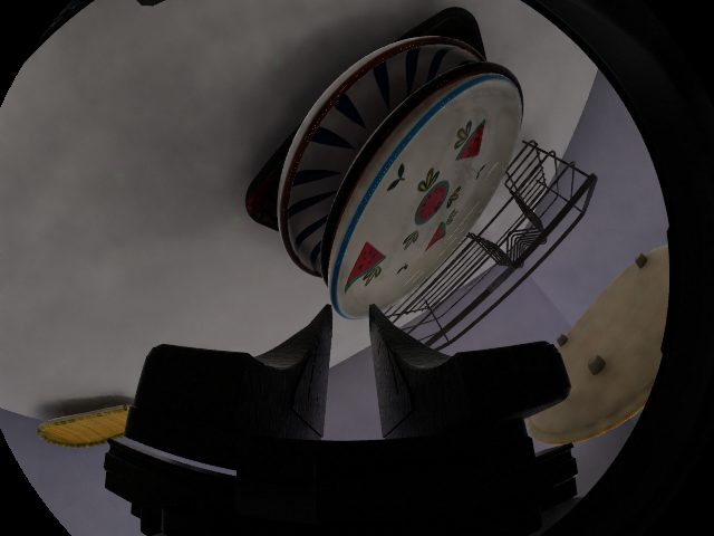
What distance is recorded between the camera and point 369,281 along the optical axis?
0.204m

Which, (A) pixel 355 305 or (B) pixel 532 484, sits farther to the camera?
(A) pixel 355 305

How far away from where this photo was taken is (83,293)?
0.132 m

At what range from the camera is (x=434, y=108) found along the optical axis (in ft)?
0.288

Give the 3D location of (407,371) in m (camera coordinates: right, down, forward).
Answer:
(0.013, 0.026, 0.064)

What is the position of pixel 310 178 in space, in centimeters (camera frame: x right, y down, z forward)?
(-2.5, -4.9, 14.0)

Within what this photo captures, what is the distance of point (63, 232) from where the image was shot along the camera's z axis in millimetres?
96

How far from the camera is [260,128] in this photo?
138mm

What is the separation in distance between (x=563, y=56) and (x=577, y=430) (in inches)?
15.23

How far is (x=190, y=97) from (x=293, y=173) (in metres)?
0.074

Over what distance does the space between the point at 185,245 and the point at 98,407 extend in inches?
14.41

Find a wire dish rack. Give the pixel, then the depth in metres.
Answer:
[582, 189], 0.219 metres

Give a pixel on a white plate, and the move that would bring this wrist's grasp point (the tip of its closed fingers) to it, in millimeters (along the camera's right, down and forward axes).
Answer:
(409, 183), offset (34, -65, 1)

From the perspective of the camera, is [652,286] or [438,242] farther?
[438,242]

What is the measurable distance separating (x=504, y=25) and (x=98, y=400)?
2.125ft

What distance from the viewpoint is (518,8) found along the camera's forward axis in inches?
4.88

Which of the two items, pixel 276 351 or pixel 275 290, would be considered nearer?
pixel 276 351

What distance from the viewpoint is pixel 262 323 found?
30.7cm

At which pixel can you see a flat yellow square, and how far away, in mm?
(97,422), 239 mm

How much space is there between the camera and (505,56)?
16.7cm
